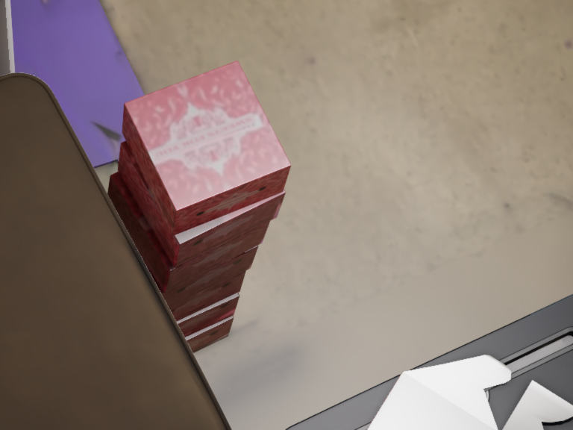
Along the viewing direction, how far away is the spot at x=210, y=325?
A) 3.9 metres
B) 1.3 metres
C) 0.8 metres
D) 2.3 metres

D) 2.3 metres

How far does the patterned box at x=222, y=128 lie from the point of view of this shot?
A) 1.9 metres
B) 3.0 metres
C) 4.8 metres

A) 1.9 metres

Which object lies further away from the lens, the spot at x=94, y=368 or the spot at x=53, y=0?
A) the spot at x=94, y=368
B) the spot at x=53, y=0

B) the spot at x=53, y=0

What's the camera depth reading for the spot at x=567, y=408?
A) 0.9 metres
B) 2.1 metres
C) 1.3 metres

B) 2.1 metres

